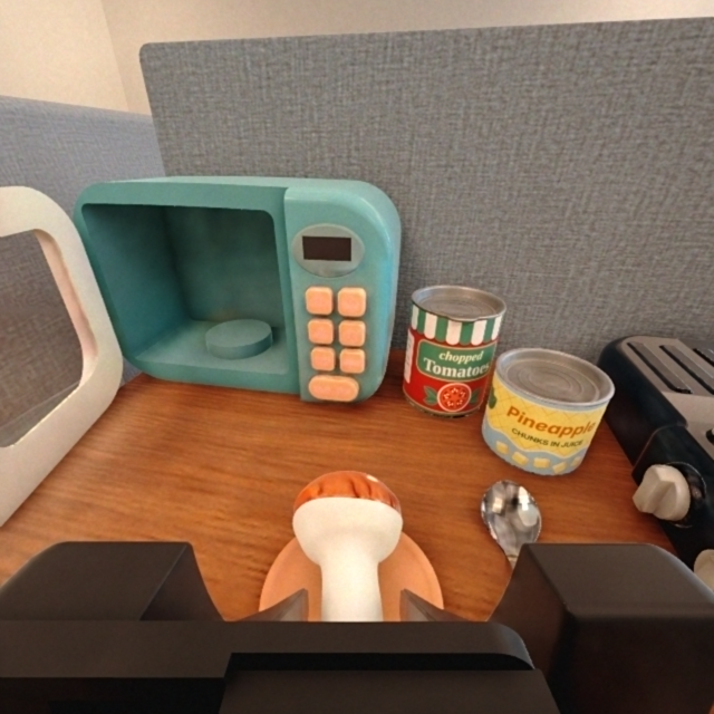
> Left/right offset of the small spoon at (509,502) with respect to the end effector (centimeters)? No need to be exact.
right: 9
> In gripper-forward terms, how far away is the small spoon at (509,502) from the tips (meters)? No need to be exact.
0.06
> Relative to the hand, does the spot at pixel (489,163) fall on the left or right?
right
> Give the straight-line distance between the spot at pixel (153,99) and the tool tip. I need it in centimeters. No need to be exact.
40
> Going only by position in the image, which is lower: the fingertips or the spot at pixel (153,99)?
the fingertips
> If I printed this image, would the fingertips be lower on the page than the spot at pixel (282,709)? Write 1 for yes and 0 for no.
0
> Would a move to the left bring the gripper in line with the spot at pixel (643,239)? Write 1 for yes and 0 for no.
0
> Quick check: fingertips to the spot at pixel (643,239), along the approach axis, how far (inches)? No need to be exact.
7
